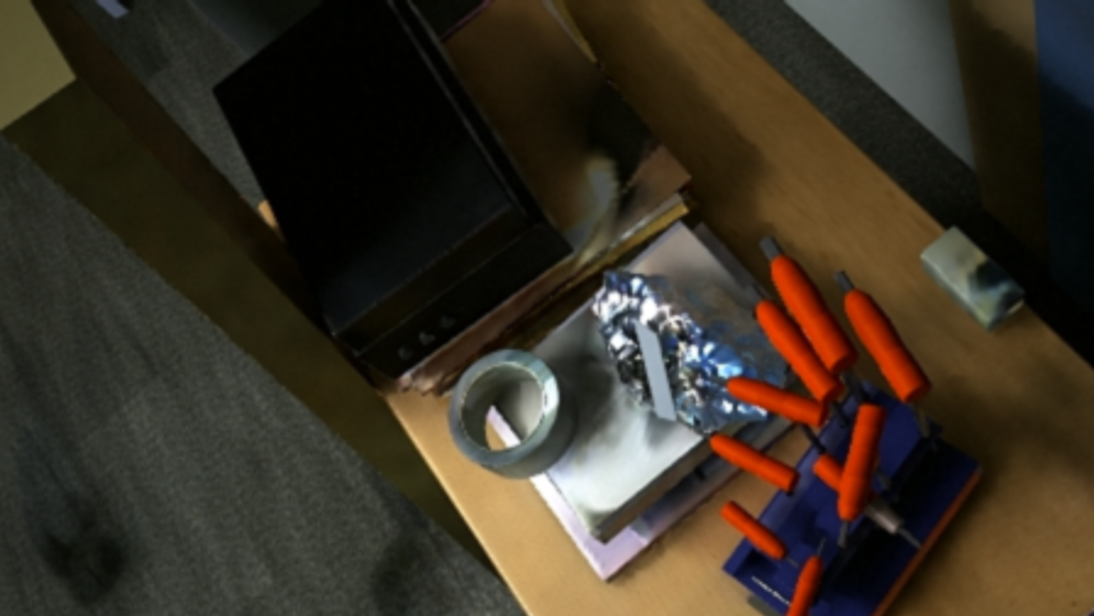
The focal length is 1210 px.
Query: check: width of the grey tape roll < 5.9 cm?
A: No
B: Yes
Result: A
